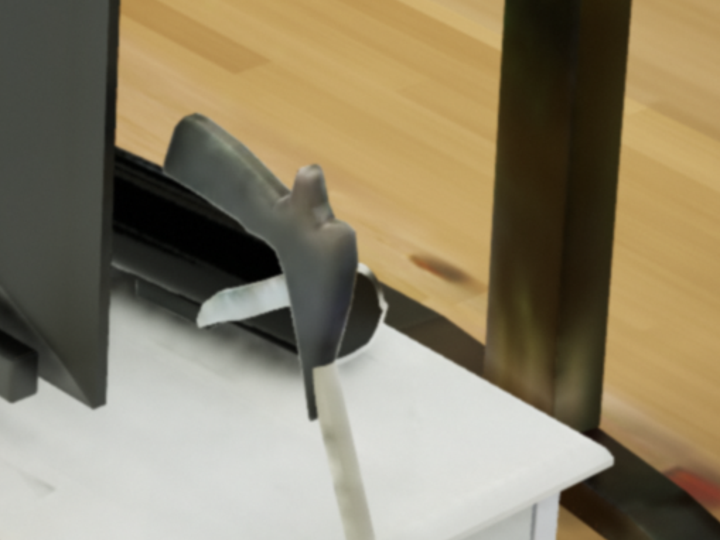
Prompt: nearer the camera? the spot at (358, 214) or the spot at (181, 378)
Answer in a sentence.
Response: Comparing how far the spot at (358, 214) and the spot at (181, 378) are from the camera, the nearer is the spot at (181, 378).

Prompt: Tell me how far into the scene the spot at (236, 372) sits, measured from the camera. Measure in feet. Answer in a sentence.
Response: The spot at (236, 372) appears at a camera distance of 7.4 feet.

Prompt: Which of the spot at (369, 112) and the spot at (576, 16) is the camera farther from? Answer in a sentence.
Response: Ranking the spot at (369, 112) and the spot at (576, 16) by depth, the farther comes out as the spot at (369, 112).

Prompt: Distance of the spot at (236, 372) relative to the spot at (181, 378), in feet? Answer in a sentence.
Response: The estimated distance from the spot at (236, 372) to the spot at (181, 378) is 0.1 feet.

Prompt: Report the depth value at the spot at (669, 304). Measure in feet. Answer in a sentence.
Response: The spot at (669, 304) has a depth from the camera of 12.0 feet.

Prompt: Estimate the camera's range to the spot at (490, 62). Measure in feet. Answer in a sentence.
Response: In camera coordinates, the spot at (490, 62) has a depth of 13.6 feet.

